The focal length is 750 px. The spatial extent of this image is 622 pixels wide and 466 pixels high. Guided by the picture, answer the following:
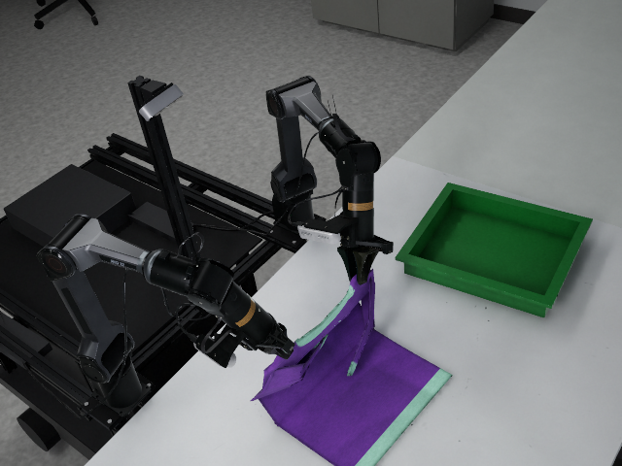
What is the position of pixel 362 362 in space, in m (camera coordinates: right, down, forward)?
(0.102, 0.260, 1.505)

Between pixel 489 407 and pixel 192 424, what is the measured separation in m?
0.562

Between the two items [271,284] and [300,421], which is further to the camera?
[271,284]

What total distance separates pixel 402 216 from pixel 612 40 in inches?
41.62

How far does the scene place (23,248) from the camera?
196.3 centimetres

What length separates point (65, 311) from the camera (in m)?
1.770

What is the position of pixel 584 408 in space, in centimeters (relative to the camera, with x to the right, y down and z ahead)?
(50.1, 32.1, 137.7)

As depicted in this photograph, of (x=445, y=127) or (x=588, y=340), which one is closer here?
(x=588, y=340)

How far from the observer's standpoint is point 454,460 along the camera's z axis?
1.326 metres

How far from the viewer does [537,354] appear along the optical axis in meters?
1.479

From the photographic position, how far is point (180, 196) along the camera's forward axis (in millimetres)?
1514

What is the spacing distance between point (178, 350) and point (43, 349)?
0.398 m

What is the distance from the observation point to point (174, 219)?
1554 mm

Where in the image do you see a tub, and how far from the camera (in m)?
(488, 244), 1.722 m

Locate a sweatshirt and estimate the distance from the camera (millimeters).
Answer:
(346, 376), 1484 millimeters

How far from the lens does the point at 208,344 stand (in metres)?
1.226

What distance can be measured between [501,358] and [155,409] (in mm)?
687

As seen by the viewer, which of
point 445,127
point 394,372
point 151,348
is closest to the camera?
point 394,372

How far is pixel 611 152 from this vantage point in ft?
6.342
